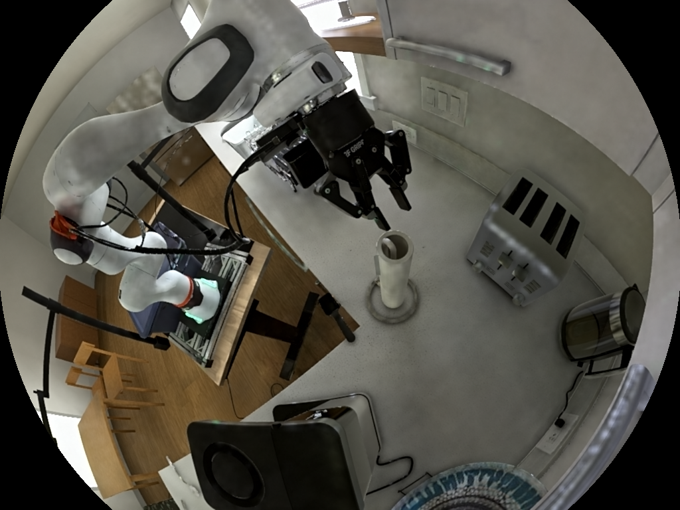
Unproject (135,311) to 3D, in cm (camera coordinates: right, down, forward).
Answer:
(-60.0, 16.5, 49.4)

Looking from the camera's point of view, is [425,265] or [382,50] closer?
[382,50]

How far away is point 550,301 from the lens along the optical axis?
0.48 meters

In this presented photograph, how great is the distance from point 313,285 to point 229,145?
112.8 cm

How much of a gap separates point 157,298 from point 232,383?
4.238 feet

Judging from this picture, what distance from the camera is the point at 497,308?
53.0cm

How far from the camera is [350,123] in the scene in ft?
0.68

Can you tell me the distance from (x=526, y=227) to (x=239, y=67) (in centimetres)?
56.9

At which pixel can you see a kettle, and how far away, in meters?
(590,331), 0.304 meters

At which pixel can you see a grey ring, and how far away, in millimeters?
[372, 285], 639 millimeters

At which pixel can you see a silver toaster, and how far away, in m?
[535,225], 0.396 m

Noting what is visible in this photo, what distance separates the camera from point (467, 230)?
2.130 ft

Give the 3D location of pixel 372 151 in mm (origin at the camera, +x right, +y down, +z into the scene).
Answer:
(36, -117, 246)

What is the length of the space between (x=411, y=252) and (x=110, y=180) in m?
0.62

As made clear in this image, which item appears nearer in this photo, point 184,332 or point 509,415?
point 509,415

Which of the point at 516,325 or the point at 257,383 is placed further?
the point at 257,383

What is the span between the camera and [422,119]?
0.72 metres

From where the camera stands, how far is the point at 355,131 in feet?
0.69

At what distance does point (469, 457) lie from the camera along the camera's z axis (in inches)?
14.68

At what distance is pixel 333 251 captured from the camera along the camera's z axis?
72.9cm

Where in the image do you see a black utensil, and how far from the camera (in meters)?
(329, 303), 0.650 meters
